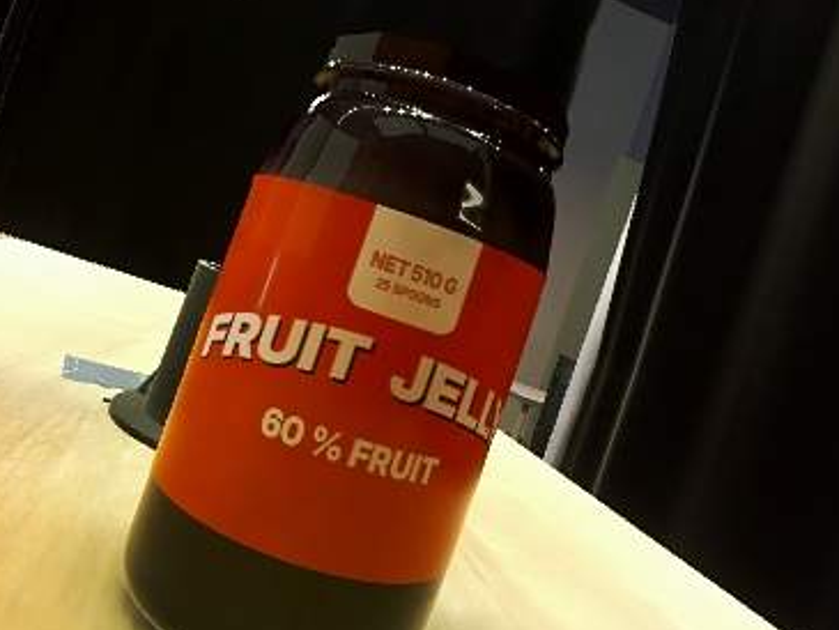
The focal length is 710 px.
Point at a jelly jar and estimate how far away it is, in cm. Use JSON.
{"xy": [309, 449], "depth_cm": 13.2}
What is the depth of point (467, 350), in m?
0.139
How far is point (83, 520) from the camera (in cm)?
18.1
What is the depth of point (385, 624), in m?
0.139
